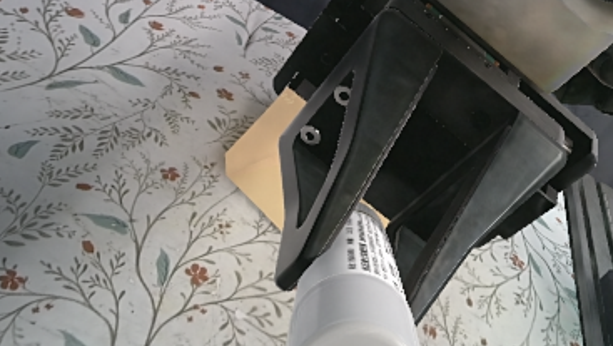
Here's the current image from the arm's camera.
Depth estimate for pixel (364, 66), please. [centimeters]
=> Depth: 17.0 centimeters.
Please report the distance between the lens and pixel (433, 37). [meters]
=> Depth: 0.179 meters.
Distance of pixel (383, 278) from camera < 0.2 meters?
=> Yes
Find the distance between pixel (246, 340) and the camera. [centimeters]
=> Its depth is about 39.5 centimeters.
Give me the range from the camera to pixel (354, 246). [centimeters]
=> Close to 14.5 centimeters.
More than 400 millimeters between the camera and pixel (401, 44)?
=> No
